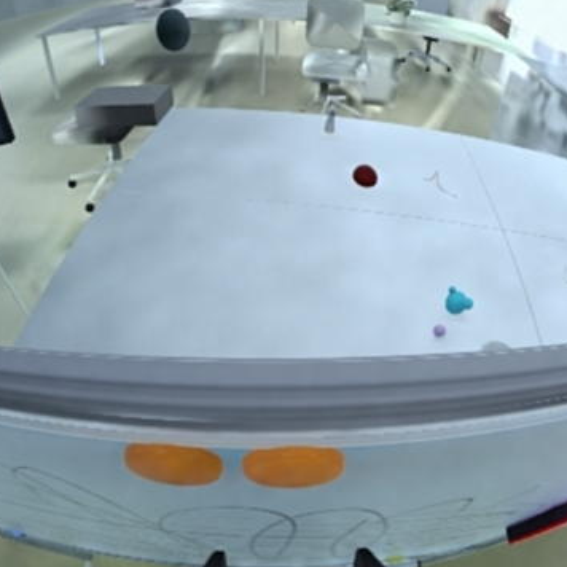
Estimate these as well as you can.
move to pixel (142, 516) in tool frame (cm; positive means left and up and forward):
[+8, -7, +8]
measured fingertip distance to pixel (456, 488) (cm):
9
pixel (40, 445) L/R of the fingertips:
left
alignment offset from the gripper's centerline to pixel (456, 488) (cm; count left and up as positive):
[-8, -2]
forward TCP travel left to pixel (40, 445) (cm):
2
